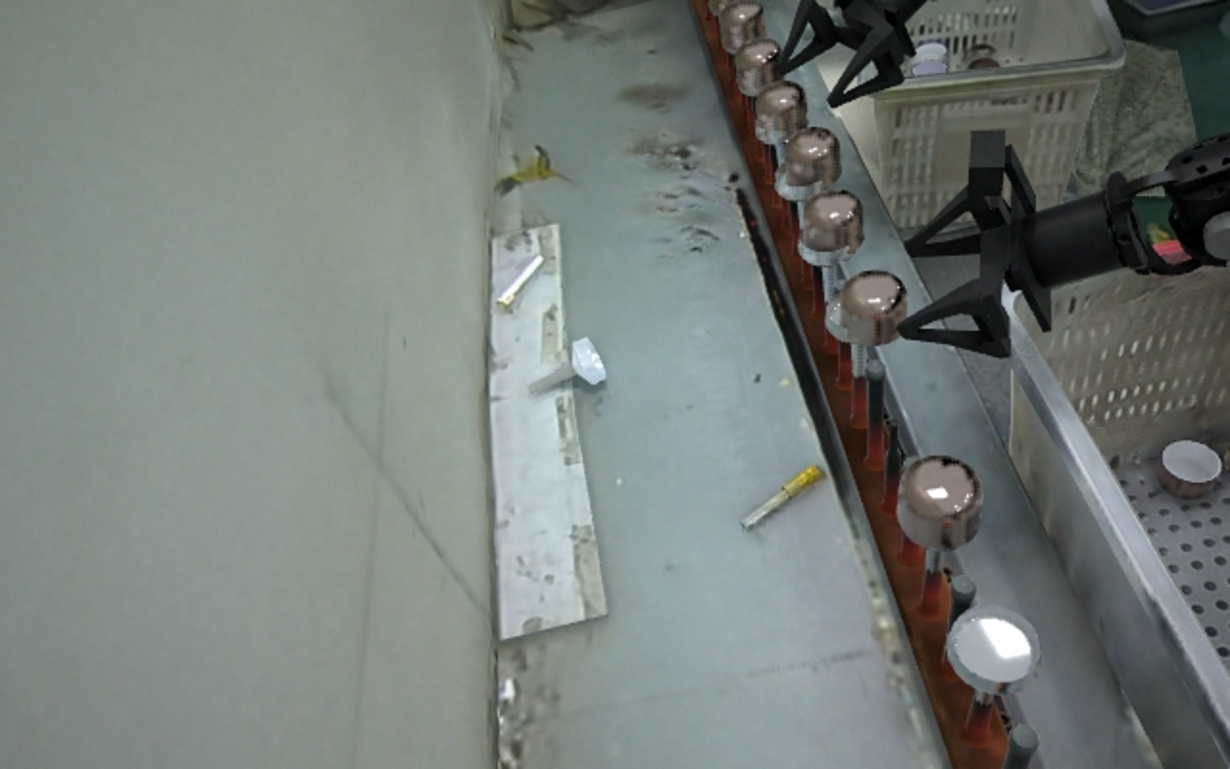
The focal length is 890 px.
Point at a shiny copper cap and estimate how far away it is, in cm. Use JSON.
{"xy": [790, 104], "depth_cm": 92.5}
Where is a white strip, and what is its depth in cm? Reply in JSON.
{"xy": [537, 589], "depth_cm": 85.4}
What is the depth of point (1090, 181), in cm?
209.9
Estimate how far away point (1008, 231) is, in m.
0.64
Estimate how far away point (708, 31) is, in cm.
142.7
